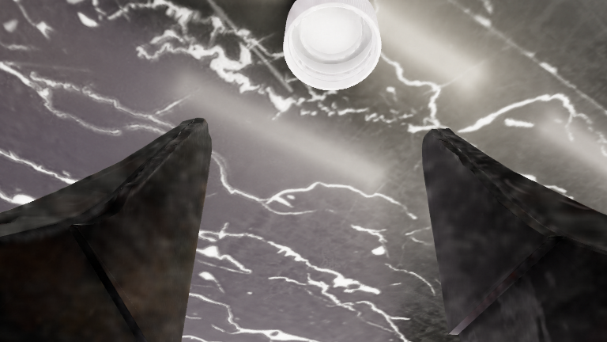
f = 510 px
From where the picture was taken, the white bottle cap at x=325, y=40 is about 6.8 in away.
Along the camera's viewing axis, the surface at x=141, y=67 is 7.2 in out.
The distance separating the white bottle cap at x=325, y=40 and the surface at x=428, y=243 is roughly 4.7 in.
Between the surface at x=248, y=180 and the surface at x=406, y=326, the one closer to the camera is the surface at x=248, y=180.
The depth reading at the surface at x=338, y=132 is 7.9 in.
